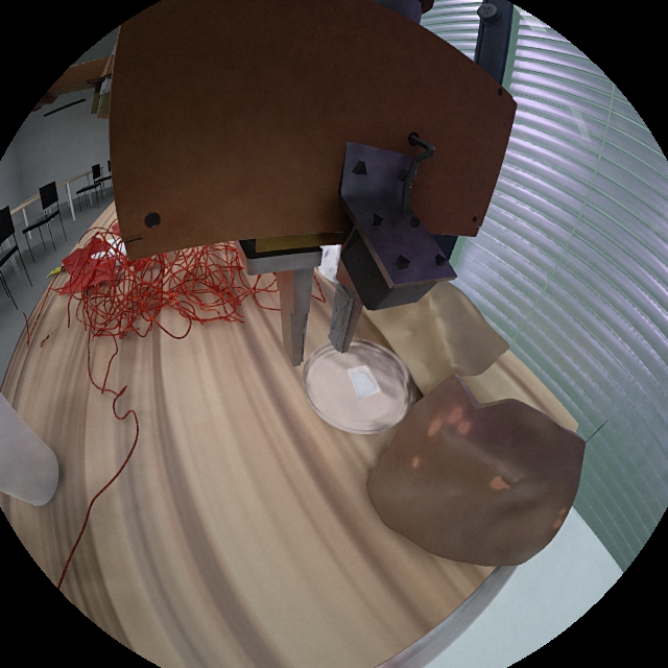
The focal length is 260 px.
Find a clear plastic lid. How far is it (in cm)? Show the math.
Pixel: (349, 392)
Opposite edges: (303, 386), (416, 386)
Size in pixels = 416 − 303 = 113 px
Actual size ≈ 9.1 cm
Distance from the camera = focal length × actual size / size in pixels = 260 × 9.1 / 113 = 20.9 cm
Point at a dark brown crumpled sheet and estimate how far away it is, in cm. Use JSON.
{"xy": [491, 487], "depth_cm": 10.2}
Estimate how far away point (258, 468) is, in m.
0.145
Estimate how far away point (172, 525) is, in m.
0.103
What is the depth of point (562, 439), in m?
0.105
